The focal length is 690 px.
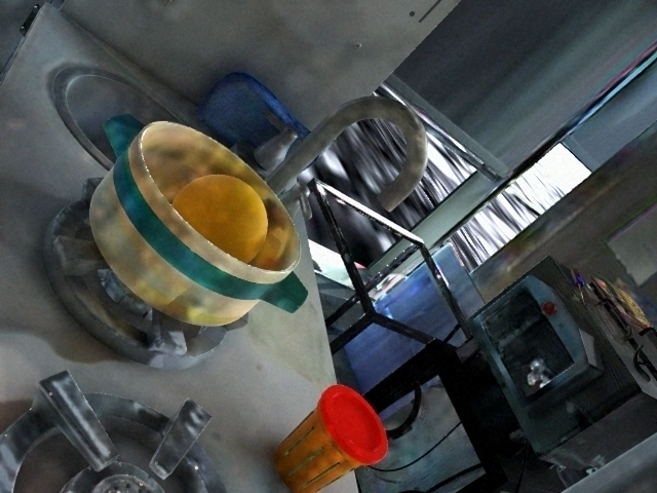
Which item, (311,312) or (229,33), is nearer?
(311,312)

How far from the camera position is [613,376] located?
167.0 centimetres

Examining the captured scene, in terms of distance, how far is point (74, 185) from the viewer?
1.530 ft

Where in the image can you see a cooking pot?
(161,151)

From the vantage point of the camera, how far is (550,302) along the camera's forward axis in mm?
1728

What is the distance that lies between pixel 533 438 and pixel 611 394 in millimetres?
228

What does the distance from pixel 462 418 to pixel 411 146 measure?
4.552ft

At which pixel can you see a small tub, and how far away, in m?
[303, 462], 0.403 m

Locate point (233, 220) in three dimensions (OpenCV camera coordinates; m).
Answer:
(-0.058, -0.016, 0.417)

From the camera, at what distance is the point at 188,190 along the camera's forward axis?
1.399 ft

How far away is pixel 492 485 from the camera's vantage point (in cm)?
171.6

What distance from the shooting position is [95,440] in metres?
0.31

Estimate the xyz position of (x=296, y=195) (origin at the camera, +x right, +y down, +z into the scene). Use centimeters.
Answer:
(-2.7, -4.3, 57.7)

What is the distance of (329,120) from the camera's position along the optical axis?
1.954ft

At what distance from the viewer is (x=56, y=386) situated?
31.0cm

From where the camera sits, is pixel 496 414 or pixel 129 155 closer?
pixel 129 155

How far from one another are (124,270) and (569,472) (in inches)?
76.37

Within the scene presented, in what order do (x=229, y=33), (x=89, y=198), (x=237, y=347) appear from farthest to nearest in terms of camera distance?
1. (x=229, y=33)
2. (x=237, y=347)
3. (x=89, y=198)

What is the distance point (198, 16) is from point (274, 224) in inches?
11.31
